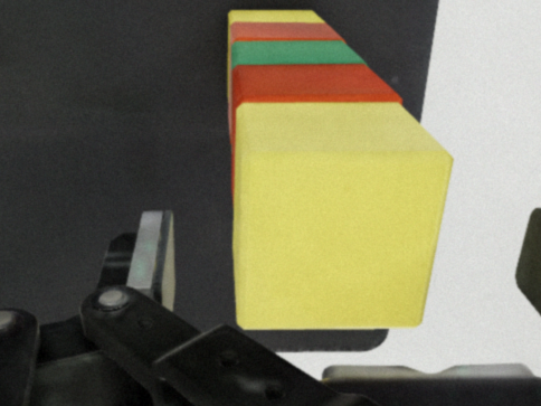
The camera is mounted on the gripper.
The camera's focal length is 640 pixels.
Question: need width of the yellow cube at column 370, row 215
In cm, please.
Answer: 5.1

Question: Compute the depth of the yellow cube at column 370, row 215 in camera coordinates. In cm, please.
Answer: 15.5

